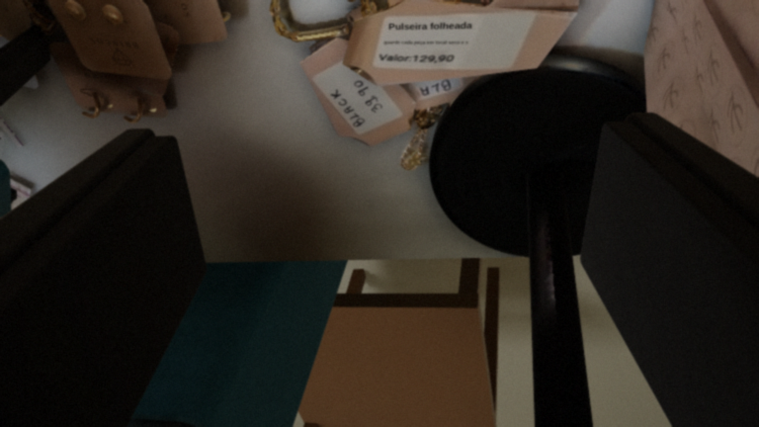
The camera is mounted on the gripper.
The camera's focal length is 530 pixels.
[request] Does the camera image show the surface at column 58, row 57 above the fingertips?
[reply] Yes.
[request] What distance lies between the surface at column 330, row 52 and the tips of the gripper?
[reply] 7.4 inches.
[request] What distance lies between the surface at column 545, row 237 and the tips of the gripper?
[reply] 6.3 inches.
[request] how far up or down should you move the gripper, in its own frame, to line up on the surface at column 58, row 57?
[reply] Down by 1.1 inches.
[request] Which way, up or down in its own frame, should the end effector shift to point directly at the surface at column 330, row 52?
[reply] Down.
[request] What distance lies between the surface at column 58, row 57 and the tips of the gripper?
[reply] 10.7 inches.
